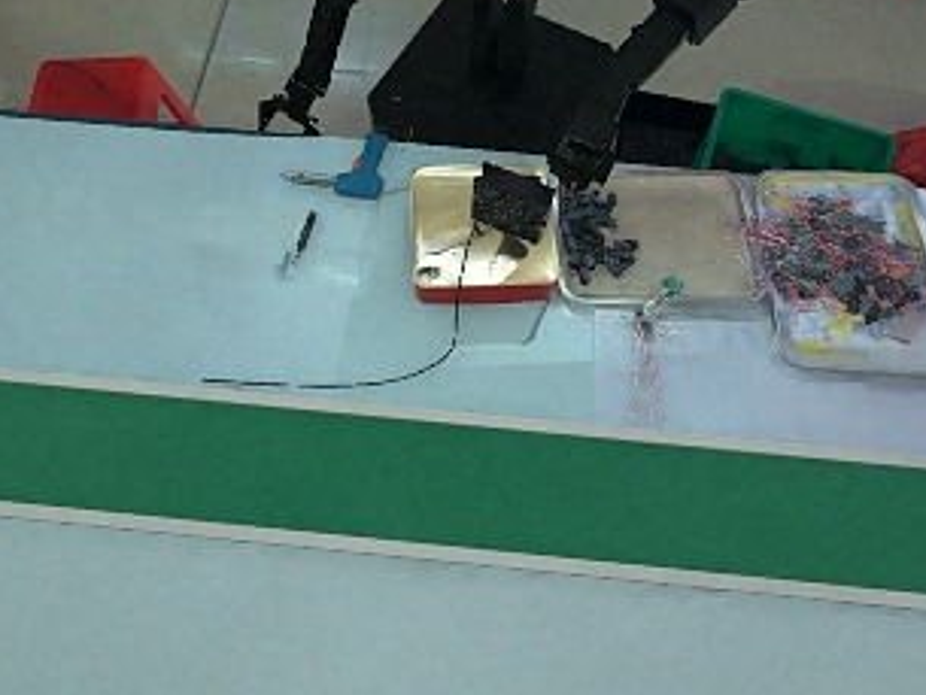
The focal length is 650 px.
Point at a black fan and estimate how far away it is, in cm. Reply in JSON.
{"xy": [496, 192], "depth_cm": 97.0}
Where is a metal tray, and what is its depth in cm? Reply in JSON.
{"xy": [900, 210], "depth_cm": 114.5}
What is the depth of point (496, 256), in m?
1.050
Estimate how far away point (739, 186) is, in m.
1.164
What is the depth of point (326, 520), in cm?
92.9
